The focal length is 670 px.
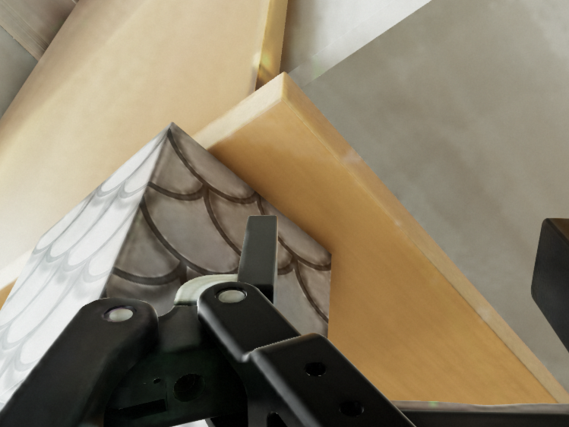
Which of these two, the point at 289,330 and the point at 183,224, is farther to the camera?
the point at 183,224

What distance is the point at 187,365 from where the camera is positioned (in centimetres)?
11.2

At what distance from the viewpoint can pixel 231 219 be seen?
0.961 feet

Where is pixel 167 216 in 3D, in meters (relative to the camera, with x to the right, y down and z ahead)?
(-0.046, 0.001, 0.261)

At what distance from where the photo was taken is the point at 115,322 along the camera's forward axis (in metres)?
0.108

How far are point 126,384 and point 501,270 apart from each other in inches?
23.14

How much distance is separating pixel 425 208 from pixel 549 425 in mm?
524

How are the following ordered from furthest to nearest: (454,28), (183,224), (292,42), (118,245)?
1. (454,28)
2. (292,42)
3. (183,224)
4. (118,245)

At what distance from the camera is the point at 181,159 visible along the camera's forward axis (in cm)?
28.8

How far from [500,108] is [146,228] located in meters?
0.372

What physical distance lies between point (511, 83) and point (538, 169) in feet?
0.297

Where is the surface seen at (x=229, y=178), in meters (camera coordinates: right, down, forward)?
(-0.026, -0.016, 0.309)

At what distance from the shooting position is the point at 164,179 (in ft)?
0.893

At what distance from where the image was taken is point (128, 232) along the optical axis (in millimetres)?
241

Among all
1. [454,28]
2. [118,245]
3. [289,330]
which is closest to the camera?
[289,330]

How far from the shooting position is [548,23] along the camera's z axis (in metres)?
0.485

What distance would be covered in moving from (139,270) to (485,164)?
405 millimetres

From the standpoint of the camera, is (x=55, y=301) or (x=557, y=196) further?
(x=557, y=196)

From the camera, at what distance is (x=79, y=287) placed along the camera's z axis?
0.241m

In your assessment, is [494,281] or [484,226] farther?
[494,281]

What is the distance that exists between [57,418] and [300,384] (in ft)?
0.104

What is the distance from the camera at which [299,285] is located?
1.006 feet

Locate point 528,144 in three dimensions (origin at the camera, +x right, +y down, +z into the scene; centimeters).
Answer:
(20.2, -5.7, 55.2)
